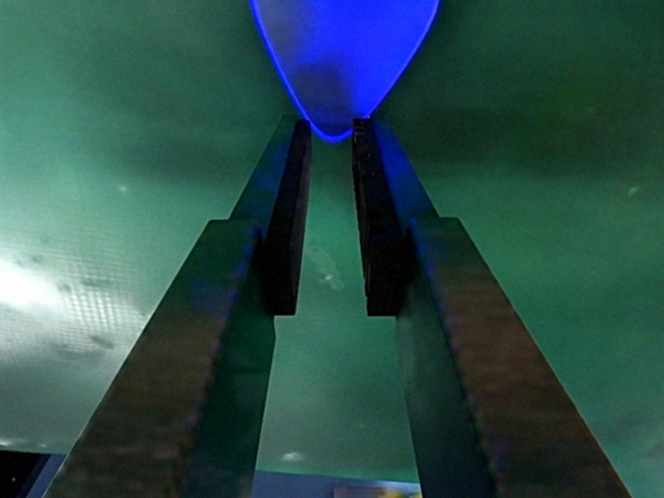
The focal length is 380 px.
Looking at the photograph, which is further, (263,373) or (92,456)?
(263,373)

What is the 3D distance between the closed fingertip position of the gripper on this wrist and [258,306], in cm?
6.2

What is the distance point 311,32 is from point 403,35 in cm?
1.9

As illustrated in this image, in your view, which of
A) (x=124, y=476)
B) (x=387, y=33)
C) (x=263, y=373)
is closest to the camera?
(x=124, y=476)

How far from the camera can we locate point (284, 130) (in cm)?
8.1

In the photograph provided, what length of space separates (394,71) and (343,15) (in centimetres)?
1.5

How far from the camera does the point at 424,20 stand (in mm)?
77

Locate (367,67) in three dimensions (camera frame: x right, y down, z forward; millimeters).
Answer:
(8, -39, 82)

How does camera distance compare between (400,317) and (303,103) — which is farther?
(303,103)

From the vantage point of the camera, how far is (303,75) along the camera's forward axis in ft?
0.272

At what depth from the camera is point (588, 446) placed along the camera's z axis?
0.022 m

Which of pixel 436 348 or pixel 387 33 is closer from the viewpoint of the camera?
pixel 436 348

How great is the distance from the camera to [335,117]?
0.289 feet

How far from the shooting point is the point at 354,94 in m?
0.085

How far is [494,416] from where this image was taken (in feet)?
0.076

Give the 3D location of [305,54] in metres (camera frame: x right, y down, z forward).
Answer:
(-0.006, -0.041, 0.081)

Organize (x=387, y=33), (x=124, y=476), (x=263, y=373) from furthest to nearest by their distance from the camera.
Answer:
(x=387, y=33)
(x=263, y=373)
(x=124, y=476)

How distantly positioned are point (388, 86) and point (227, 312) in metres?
0.071

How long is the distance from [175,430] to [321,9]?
8.0 cm

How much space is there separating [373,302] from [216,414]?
0.028 m

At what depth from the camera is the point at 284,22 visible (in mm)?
77

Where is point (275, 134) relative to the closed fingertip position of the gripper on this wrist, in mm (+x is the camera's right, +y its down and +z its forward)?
(-12, 3, -14)

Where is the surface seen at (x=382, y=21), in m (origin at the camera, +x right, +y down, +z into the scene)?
(0.010, -0.046, 0.077)

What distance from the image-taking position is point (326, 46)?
0.080 m

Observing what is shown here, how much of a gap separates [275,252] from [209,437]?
24 millimetres

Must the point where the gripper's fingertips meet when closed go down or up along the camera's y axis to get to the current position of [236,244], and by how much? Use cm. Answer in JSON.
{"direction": "down", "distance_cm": 2.6}
